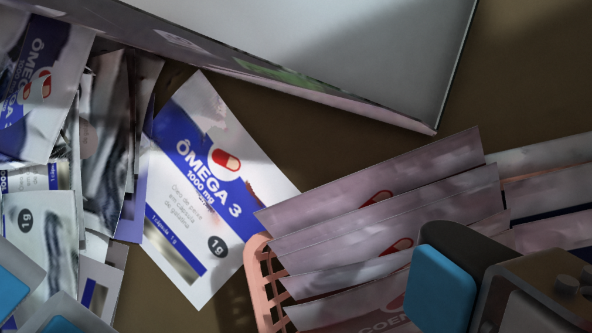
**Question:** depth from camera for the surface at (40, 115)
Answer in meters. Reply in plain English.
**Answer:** About 0.232m.

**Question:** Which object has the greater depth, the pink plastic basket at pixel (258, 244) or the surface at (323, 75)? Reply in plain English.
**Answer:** My answer is the surface at (323, 75).

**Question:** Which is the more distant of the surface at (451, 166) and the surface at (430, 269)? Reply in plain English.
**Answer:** The more distant is the surface at (451, 166).

